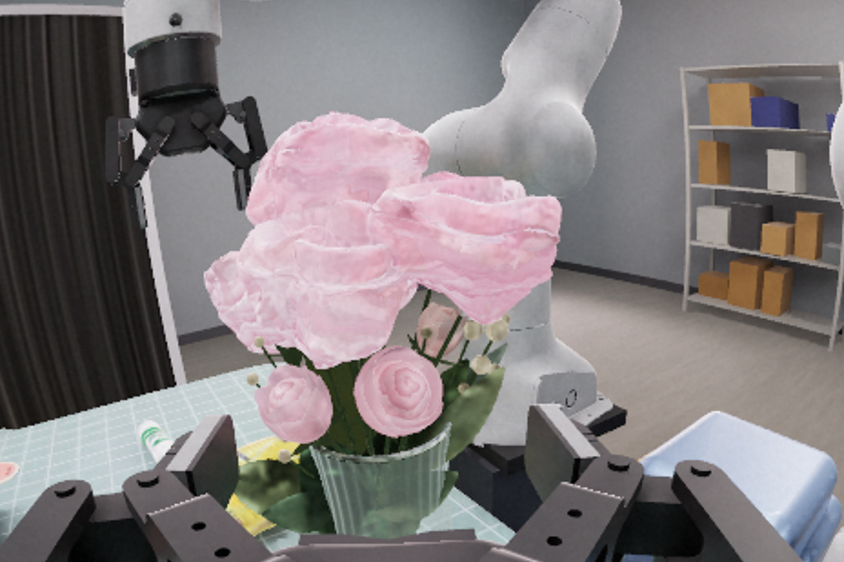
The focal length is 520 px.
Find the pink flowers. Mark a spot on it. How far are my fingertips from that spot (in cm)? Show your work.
Where the fingertips would meet: at (381, 433), depth ≈ 15.4 cm
Pink flowers: at (317, 301), depth ≈ 14.6 cm
Ahead = object depth - fingertip depth = 14.6 - 15.4 = -0.8 cm
Right of the fingertips ≈ -1.8 cm
Down from the fingertips ≈ -3.8 cm
Total distance = sqrt(ahead^2 + right^2 + down^2) = sqrt((-0.8)^2 + (-1.8)^2 + (-3.8)^2) = 4.3 cm
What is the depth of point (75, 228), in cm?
133.9
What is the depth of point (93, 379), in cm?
145.4
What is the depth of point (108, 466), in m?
0.655
